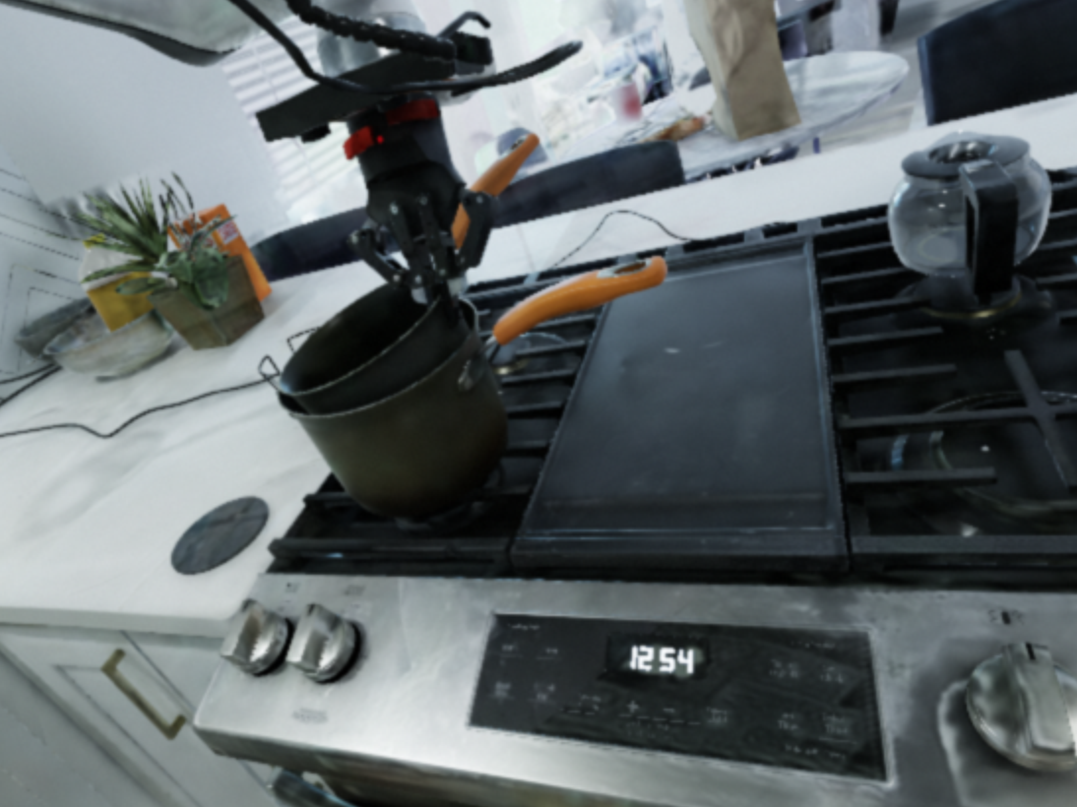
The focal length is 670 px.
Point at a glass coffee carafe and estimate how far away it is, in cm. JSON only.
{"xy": [983, 201], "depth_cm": 52.1}
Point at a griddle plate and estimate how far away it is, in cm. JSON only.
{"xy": [692, 372], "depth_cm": 63.8}
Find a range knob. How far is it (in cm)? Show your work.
Location: (319, 636)
Endpoints: (295, 632), (348, 658)
Apparent span = sqrt((348 - 295)**2 + (658 - 632)**2) = 59 px
Real span ~ 4.5 cm
Distance = focal length * real span / apparent span = 670 * 4.5 / 59 = 51.1 cm
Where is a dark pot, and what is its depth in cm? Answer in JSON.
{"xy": [447, 418], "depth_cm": 54.8}
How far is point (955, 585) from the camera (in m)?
0.40
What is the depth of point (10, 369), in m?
1.52
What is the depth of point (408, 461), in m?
0.55
